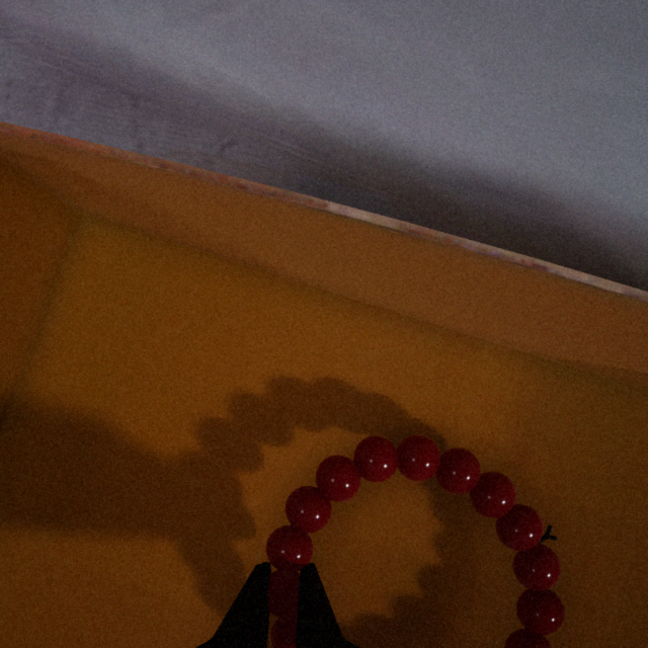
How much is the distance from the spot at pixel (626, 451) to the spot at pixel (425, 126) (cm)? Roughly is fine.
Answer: 9 centimeters
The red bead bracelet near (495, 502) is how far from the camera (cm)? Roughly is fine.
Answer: 16 centimeters
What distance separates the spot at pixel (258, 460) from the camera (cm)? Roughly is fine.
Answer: 18 centimeters
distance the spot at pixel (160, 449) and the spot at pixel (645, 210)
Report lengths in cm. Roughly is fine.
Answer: 13 centimeters
